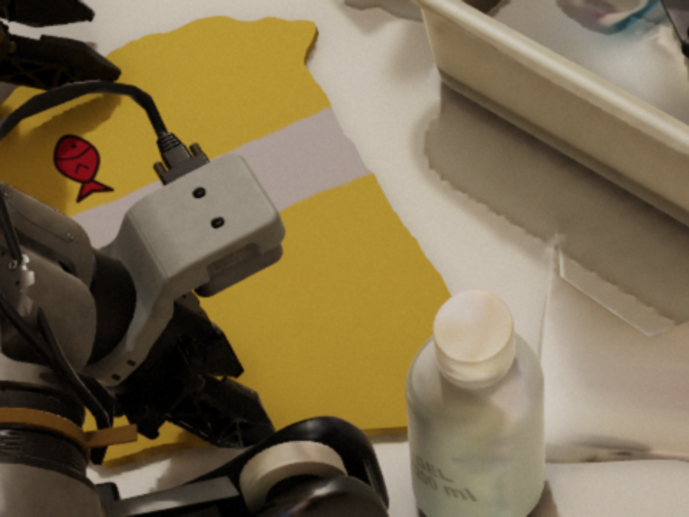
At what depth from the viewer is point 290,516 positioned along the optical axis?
105.4 cm

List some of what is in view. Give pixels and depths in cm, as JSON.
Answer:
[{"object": "white plastic bin", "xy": [521, 73], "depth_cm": 124.6}]

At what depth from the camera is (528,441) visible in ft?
3.582

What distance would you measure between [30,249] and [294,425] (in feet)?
0.484

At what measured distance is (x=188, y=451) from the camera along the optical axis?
1.165 m

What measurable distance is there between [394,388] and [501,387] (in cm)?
11.5

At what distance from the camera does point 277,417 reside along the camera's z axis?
1168mm

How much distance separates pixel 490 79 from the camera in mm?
1273

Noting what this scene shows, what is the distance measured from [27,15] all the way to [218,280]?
1.046ft

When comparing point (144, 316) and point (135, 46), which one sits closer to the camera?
point (144, 316)

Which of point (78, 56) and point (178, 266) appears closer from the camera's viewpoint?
point (178, 266)

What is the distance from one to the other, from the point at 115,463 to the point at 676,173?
0.300m

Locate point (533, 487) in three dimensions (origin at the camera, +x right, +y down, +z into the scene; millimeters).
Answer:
(83, 101, 1119)

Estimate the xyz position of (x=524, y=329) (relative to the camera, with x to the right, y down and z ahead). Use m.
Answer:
(0.086, 0.034, 1.203)

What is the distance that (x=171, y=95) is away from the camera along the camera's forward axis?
1313mm

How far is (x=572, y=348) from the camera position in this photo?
46.83 inches

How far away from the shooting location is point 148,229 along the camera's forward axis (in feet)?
3.491

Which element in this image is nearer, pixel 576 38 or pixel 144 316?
pixel 144 316
